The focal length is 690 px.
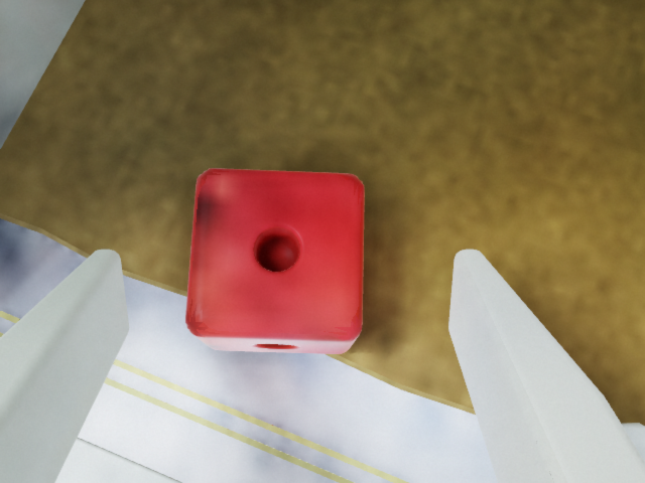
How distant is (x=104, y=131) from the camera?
180mm

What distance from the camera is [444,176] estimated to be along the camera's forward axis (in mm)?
180

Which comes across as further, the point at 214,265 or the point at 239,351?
the point at 239,351

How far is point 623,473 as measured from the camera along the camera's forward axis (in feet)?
0.246

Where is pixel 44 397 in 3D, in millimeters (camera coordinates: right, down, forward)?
(-39, 22, 97)

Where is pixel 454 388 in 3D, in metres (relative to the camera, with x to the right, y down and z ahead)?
(0.032, 0.036, 0.166)

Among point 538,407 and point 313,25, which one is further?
point 313,25

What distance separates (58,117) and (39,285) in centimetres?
4.5

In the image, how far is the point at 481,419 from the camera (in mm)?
110

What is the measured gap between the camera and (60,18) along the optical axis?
7.17 inches

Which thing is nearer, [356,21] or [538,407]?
[538,407]

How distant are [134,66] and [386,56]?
68 millimetres

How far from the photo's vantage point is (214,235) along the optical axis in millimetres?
137

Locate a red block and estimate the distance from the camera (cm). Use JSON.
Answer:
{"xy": [282, 230], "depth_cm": 14.0}

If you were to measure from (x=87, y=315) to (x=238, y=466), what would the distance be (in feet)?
0.216

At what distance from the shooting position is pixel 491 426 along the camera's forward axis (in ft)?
0.340

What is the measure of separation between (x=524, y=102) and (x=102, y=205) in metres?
0.115

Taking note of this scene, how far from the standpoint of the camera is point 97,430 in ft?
0.536
